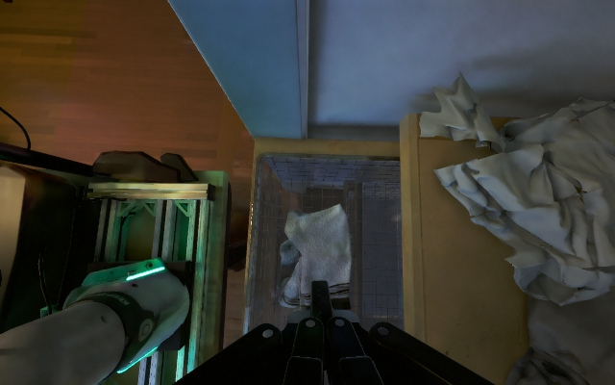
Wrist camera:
Which one is deeper in the image, point (447, 376) or the light grey cloth at (519, 174)?
The light grey cloth at (519, 174) is the more distant one.
Depth-wise, point (67, 218) or point (140, 91): which comes first?
It looks like point (67, 218) is nearer.
Depth check: which is nearer the camera, point (307, 337) or point (271, 85)?
Pretty sure it's point (307, 337).
What's the distance from my viewpoint to point (148, 151)?
I'd say 1.409 m.
I'd like the distance from the camera to point (3, 226).
Maybe 0.341 m.
How far from the light grey cloth at (519, 174) is point (67, 218)?
I get 0.792 m.
